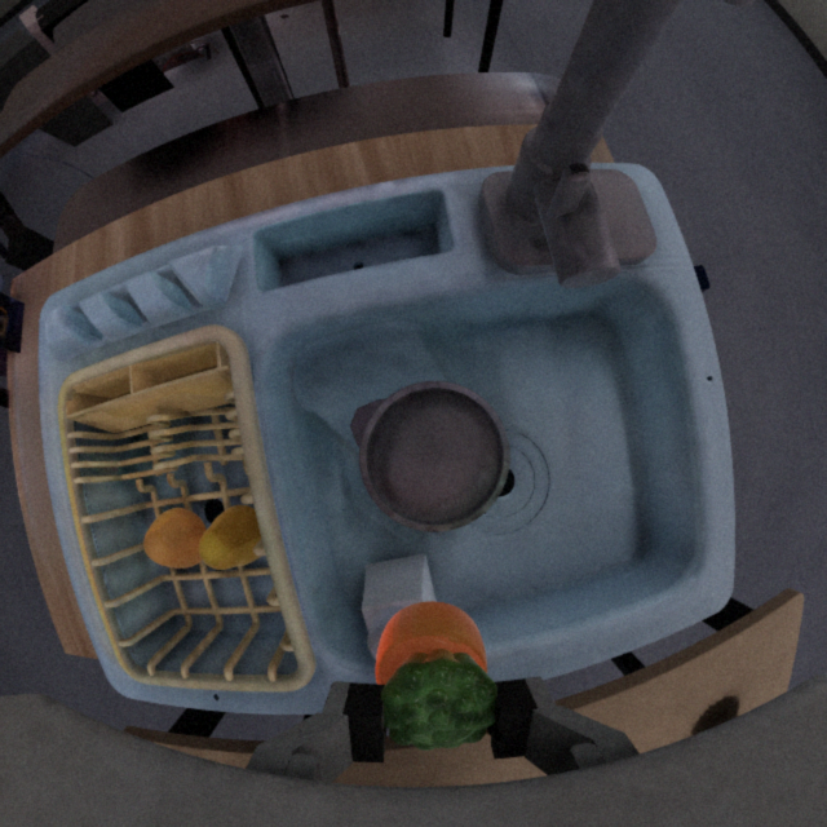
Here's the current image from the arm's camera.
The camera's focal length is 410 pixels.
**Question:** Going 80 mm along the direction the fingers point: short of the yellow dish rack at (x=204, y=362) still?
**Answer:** yep

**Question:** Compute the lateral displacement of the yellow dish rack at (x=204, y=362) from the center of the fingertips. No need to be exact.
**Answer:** Roughly 0.12 m to the left.

